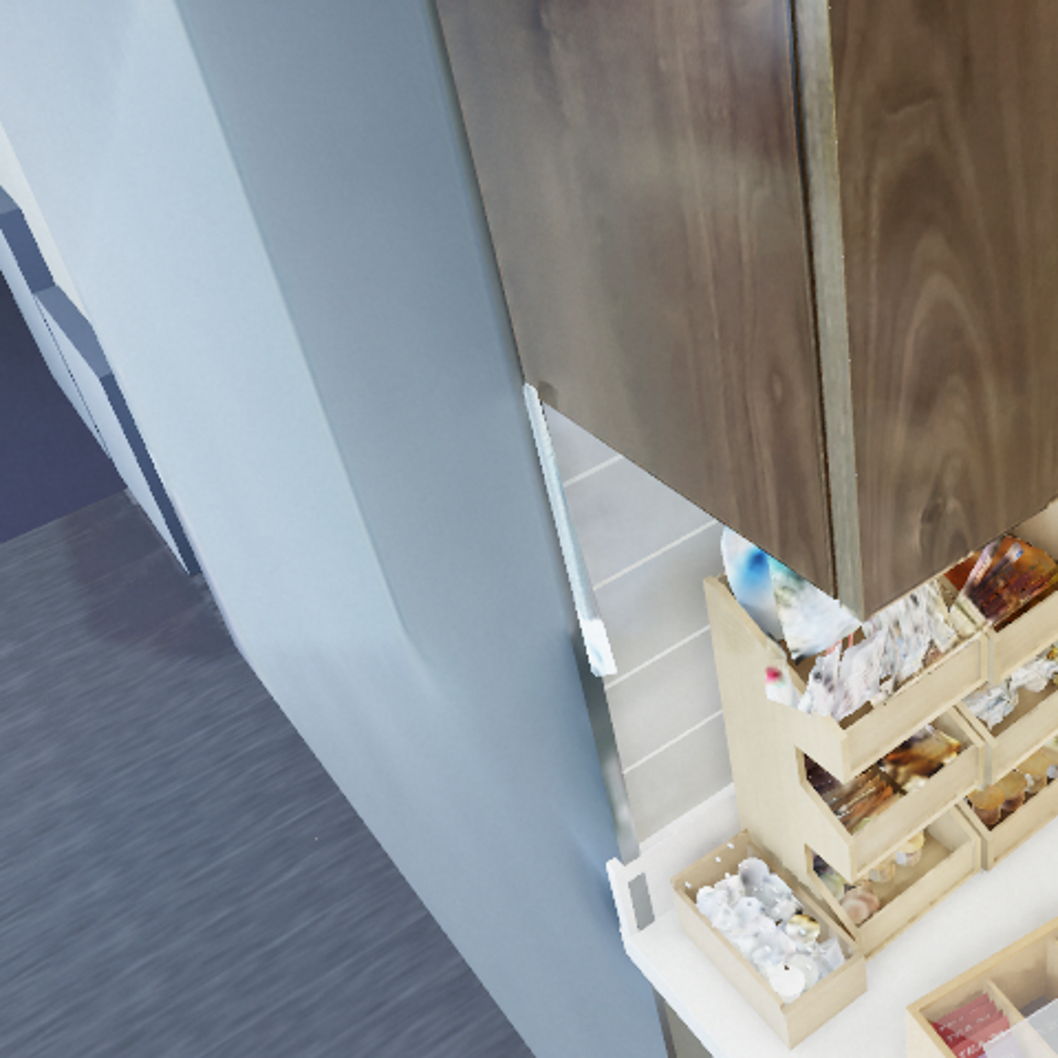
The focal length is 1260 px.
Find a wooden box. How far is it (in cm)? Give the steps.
Location: (836, 984)
Edges: (698, 859), (838, 1013)
Span in the image = sqrt((838 - 698)^2 + (1013 - 859)^2) = 208 px
Actual span ≈ 18.3 cm
Distance from the camera = focal length * actual span / span in the image = 1260 * 18.3 / 208 = 110.9 cm
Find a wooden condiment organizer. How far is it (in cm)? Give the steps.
Location: (763, 721)
Edges: (731, 765), (982, 771)
Span in the image = sqrt((982 - 731)^2 + (771 - 765)^2) = 251 px
Actual span ≈ 22.7 cm
Distance from the camera = focal length * actual span / span in the image = 1260 * 22.7 / 251 = 114.0 cm
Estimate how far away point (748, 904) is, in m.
1.16
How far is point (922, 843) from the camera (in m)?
1.23
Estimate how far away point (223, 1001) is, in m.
2.28
